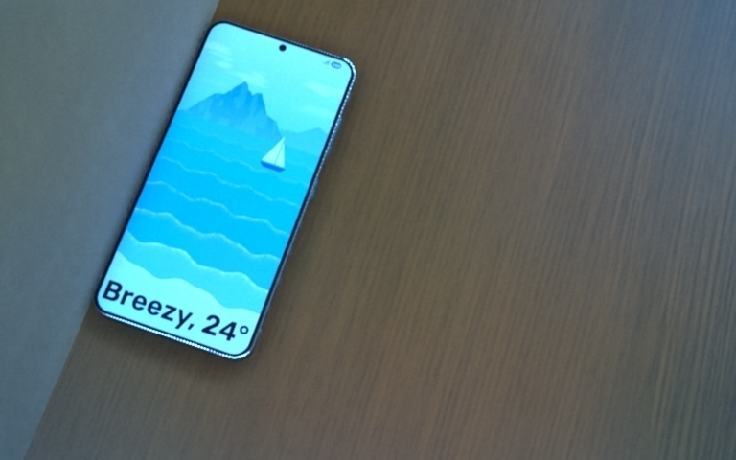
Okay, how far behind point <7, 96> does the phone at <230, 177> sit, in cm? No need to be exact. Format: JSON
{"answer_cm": 19}

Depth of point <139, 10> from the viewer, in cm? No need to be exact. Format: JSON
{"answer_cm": 45}

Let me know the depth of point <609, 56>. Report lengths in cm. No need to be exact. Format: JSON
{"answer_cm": 59}

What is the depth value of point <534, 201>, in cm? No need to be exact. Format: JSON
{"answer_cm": 56}

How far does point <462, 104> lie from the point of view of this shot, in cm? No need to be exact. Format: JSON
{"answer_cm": 58}

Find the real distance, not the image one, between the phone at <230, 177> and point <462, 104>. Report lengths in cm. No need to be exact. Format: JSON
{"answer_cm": 11}

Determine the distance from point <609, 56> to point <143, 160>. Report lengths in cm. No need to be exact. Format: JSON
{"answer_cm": 22}

